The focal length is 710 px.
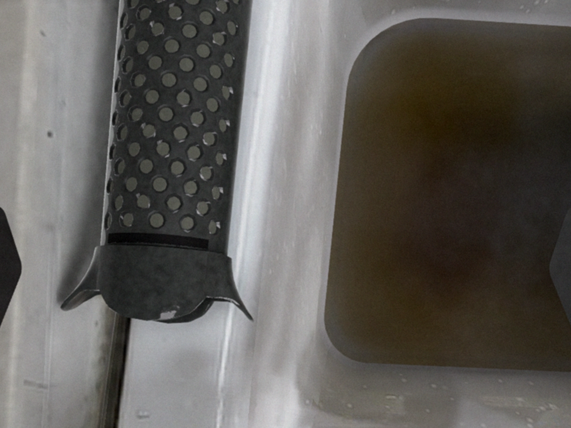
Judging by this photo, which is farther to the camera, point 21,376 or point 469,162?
point 469,162

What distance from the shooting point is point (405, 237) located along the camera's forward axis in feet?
1.51

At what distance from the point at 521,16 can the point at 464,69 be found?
0.173 feet

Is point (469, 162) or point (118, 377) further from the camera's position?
point (469, 162)

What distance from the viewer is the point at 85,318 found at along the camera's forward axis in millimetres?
262

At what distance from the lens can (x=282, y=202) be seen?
0.30 m

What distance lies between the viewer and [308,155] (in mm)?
354

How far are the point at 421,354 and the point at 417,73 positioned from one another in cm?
18.7

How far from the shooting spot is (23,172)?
0.23 meters

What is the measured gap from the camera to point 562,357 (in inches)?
17.58

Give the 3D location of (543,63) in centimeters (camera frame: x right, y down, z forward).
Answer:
(17.5, -10.2, 48.3)

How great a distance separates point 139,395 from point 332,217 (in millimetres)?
225

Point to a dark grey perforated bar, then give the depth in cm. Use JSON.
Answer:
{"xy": [192, 91], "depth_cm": 23.3}

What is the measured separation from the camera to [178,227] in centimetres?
22.6

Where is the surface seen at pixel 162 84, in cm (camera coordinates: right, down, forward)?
(-4.0, -4.2, 23.2)

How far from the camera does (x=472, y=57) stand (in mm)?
483

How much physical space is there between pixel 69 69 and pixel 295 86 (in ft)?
0.33
